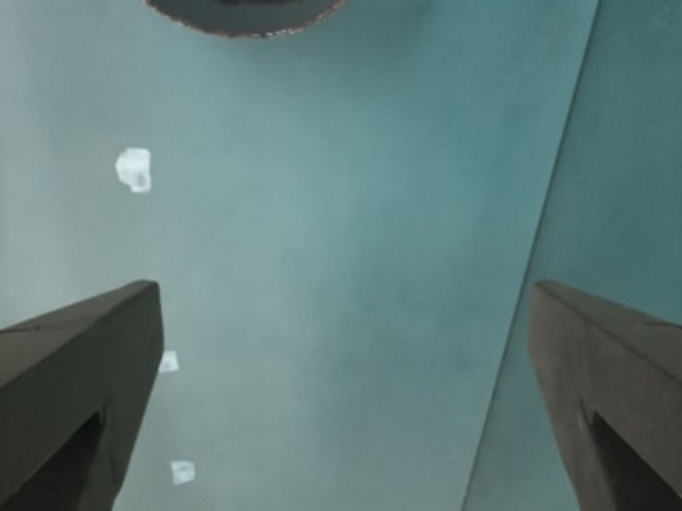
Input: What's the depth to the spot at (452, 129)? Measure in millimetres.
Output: 269
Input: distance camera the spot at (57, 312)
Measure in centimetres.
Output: 9.9
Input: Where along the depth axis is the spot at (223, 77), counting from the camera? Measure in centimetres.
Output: 25.4
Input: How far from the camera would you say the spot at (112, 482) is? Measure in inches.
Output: 3.9
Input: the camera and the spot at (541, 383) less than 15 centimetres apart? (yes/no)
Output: Yes
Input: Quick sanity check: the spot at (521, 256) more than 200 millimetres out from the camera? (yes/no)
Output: Yes
